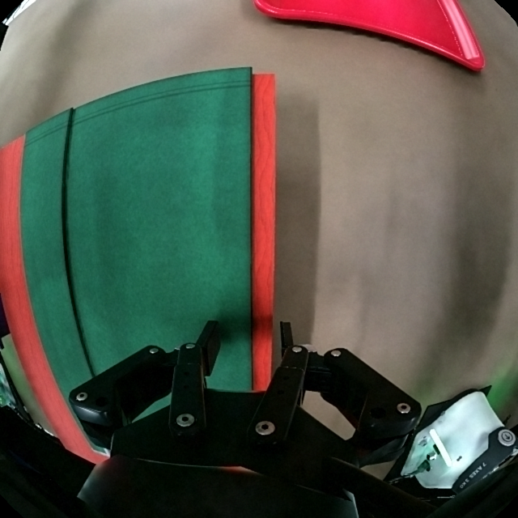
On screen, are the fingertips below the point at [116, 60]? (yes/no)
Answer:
Yes.
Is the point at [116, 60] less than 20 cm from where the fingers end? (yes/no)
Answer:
No
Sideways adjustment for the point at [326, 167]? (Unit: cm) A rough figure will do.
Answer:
I need to move sideways to line up with the point at [326, 167], and the move is 7 cm right.
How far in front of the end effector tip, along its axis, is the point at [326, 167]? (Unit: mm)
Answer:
To be level with the point at [326, 167], the gripper must still advance 81 mm.
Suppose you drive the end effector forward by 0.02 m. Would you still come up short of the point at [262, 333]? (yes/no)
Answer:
No
